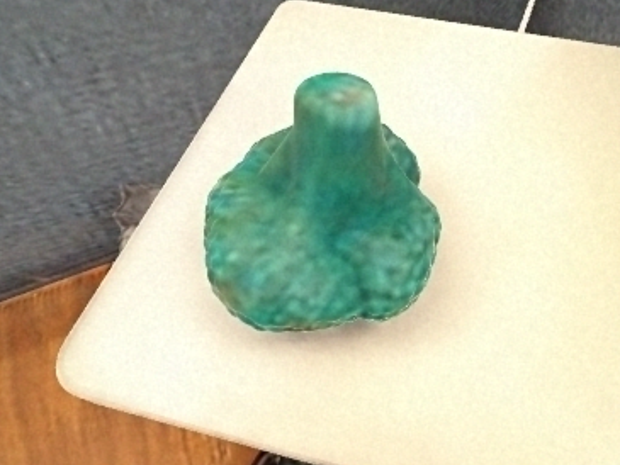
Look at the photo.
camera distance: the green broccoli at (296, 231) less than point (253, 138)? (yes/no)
yes

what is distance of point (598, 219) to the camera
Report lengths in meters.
0.102 m

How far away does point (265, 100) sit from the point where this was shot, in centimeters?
14.0 cm

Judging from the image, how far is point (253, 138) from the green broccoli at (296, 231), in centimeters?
6.3 cm

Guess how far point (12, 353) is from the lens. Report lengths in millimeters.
217 mm

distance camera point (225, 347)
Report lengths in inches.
3.8 in

